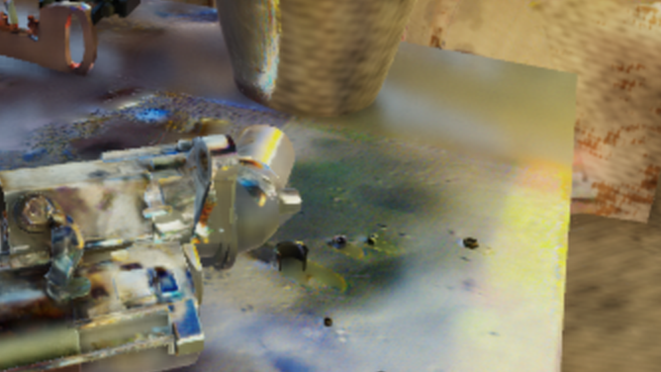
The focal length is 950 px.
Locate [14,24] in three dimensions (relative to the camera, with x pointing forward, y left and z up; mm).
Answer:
(1309, 451, 229)

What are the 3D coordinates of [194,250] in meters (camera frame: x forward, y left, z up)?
(0.807, 0.116, -0.054)

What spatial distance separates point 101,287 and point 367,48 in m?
0.57

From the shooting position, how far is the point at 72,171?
793 mm

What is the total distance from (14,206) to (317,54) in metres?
0.54

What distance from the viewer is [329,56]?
47.08 inches

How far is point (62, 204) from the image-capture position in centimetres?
76.3

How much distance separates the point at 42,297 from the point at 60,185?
0.09m

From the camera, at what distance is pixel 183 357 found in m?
0.79

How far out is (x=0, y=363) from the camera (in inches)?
27.82

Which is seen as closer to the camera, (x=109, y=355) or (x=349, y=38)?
(x=109, y=355)

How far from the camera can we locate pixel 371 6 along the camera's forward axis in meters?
1.15

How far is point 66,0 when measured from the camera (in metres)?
1.34

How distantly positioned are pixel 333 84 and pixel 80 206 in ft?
1.75

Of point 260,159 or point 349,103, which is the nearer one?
point 260,159

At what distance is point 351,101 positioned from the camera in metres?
1.27

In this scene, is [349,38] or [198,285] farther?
[349,38]

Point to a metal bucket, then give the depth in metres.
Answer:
[323, 8], 1.137 metres
